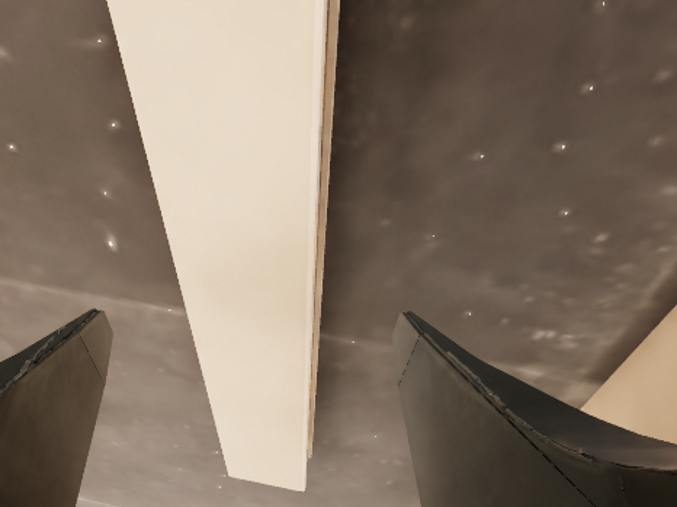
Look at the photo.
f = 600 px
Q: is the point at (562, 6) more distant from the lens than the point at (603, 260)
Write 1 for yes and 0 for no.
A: 0
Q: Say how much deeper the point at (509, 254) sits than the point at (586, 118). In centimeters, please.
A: roughly 3.4 centimetres
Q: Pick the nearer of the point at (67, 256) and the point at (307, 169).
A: the point at (307, 169)
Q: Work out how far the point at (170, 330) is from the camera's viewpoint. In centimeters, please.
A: roughly 21.9 centimetres
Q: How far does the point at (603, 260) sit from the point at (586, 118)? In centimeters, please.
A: roughly 4.5 centimetres
